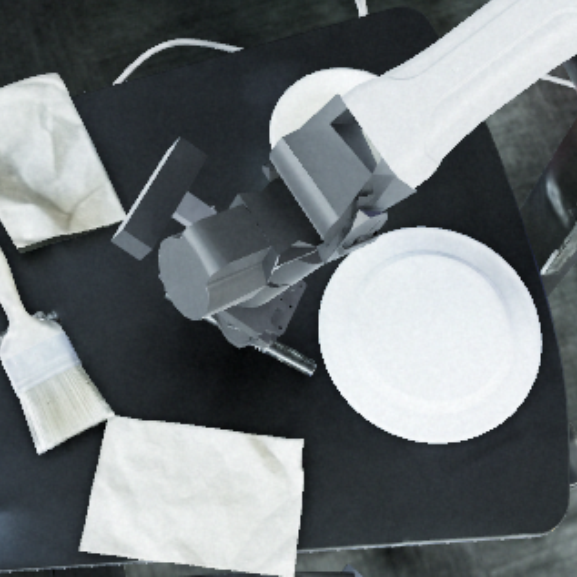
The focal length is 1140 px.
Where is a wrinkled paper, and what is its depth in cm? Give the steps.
Location: (186, 521)
Edge pixels: (92, 483), (300, 508)
Size in pixels = sqrt((300 - 92)**2 + (508 - 483)**2) = 209 px
Physical size ~ 16.6 cm
Depth = focal length * physical size / size in pixels = 1140 * 16.6 / 209 = 90.5 cm
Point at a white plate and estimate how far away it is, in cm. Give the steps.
Location: (414, 312)
Edge pixels: (318, 334), (540, 334)
Size in pixels = 540 - 318 = 222 px
Physical size ~ 19.2 cm
Depth = focal length * physical size / size in pixels = 1140 * 19.2 / 222 = 98.6 cm
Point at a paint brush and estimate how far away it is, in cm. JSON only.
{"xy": [48, 363], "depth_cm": 93.4}
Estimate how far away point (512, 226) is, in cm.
103.0
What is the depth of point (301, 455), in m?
0.911
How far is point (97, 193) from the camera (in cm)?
100.8
